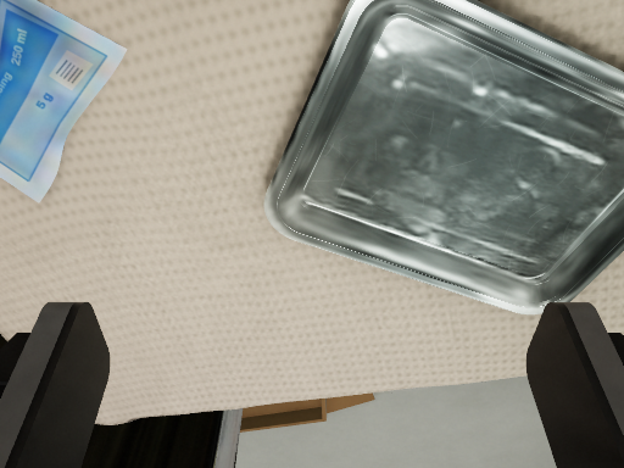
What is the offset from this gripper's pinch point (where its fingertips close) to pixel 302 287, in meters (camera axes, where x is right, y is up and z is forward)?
(-0.009, -0.029, 0.361)

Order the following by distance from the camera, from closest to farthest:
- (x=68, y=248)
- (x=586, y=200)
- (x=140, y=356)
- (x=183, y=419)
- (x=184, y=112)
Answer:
(x=184, y=112)
(x=586, y=200)
(x=68, y=248)
(x=140, y=356)
(x=183, y=419)

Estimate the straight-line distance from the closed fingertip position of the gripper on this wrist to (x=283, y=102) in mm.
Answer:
275

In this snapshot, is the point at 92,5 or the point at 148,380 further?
the point at 148,380

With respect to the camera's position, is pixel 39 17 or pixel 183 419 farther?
pixel 183 419

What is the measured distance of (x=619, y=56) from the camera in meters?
0.342

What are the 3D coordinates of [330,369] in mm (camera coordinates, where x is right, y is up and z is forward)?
(18, -129, 546)

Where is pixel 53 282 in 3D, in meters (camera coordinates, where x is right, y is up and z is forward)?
(-0.221, -0.041, 0.489)

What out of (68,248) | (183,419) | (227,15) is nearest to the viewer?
(227,15)

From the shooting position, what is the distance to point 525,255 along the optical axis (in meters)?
0.441

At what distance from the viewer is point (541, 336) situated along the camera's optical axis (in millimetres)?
110

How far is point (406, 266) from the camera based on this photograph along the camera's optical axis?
17.04 inches

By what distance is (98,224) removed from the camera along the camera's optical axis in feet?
1.461

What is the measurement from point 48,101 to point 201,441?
0.879 meters

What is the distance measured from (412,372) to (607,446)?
0.471 meters

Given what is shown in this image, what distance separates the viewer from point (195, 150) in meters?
0.398

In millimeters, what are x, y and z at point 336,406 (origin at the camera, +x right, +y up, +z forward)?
(81, -556, 1850)

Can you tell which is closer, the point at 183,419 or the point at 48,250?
the point at 48,250

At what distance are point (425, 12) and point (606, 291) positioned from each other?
0.281 metres

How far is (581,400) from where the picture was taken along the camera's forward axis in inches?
3.68

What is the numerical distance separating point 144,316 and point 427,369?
0.265 meters

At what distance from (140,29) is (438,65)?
181mm

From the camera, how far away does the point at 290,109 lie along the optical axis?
0.374 metres

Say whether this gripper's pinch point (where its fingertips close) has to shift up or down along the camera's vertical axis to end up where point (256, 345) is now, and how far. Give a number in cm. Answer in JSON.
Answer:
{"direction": "down", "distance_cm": 8.8}

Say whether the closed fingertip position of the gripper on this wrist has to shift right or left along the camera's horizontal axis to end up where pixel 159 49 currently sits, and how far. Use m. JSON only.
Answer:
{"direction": "left", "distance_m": 0.095}

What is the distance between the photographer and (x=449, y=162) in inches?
15.43

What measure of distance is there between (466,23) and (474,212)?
145 mm
